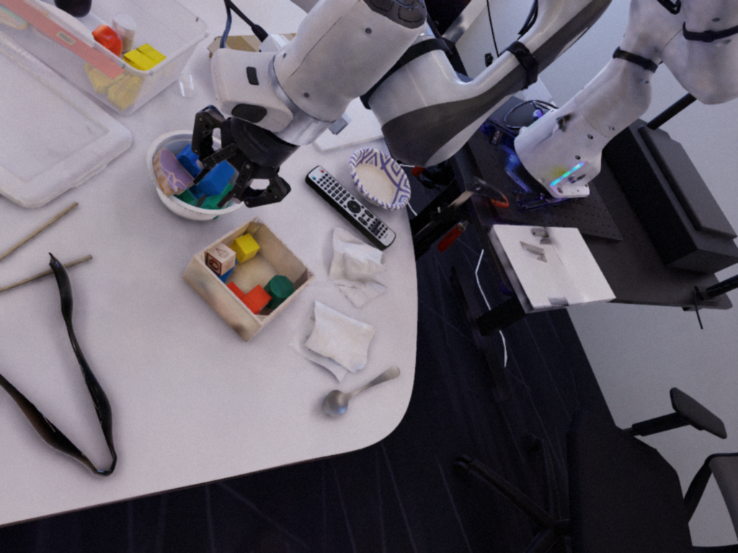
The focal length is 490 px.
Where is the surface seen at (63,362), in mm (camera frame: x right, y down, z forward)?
(-356, 100, 568)

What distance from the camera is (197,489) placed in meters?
1.260

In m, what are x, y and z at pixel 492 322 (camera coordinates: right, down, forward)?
(0.501, 0.186, 1.979)

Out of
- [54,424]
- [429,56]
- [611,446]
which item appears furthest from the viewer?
[611,446]

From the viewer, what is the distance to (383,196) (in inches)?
40.26

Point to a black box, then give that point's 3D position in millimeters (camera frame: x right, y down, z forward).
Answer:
[626, 148], at (733, -364, 1388)

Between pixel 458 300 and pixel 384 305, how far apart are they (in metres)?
1.340

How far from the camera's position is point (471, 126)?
50.4cm

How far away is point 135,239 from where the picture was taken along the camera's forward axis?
688mm

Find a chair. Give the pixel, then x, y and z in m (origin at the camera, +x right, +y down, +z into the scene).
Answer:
[612,500], at (0.666, 0.613, 1.332)

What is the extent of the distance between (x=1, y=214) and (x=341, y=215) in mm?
520

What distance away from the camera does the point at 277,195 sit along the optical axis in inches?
23.30

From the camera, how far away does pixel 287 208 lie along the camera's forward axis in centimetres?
86.8

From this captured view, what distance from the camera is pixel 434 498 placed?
5.325 ft

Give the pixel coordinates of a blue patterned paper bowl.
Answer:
(368,173)

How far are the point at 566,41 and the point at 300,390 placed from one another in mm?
547

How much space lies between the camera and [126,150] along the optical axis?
74.9cm

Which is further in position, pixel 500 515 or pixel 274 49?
pixel 500 515

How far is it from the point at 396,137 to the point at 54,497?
51.6 cm
